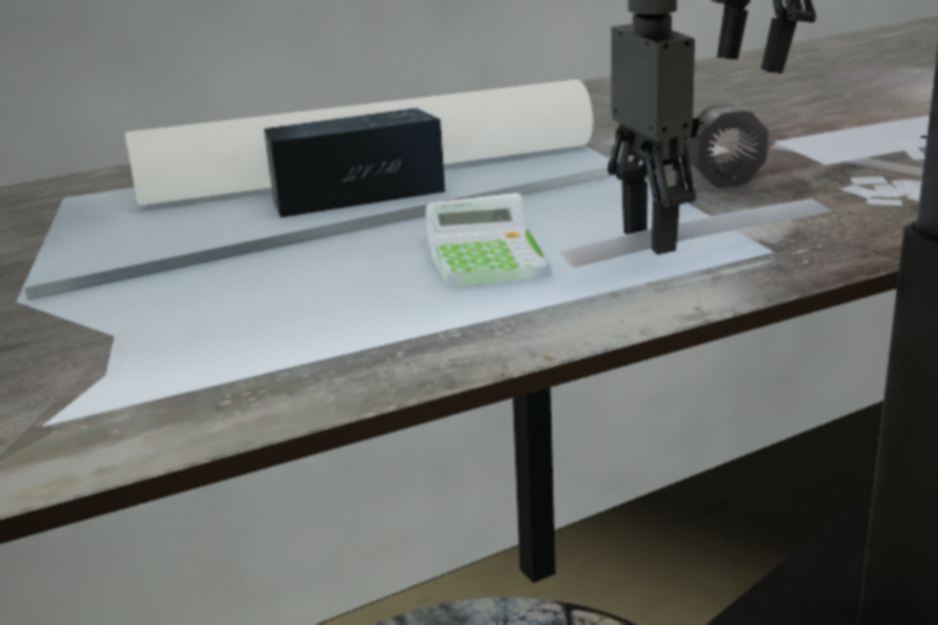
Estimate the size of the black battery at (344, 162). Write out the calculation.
Physical size ~ 21.2 cm
Edges: (269, 173), (442, 149)
Apparent size = sqrt((442 - 269)**2 + (173 - 149)**2) = 175 px
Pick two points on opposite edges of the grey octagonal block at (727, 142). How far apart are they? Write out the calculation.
Physical size ~ 9.8 cm
Edges: (700, 174), (753, 114)
Apparent size = sqrt((753 - 700)**2 + (174 - 114)**2) = 80 px
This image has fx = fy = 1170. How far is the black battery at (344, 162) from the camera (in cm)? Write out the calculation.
Depth = focal length * physical size / apparent size = 1170 * 21.2 / 175 = 141.7 cm
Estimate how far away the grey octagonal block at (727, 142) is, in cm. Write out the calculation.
Depth = focal length * physical size / apparent size = 1170 * 9.8 / 80 = 143.3 cm
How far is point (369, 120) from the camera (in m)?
1.428
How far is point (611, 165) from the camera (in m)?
1.207
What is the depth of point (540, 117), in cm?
155.6
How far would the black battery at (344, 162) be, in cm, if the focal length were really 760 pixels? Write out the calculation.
Depth = focal length * physical size / apparent size = 760 * 21.2 / 175 = 92.1 cm
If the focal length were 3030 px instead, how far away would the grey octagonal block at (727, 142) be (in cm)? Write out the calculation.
Depth = focal length * physical size / apparent size = 3030 * 9.8 / 80 = 371.2 cm
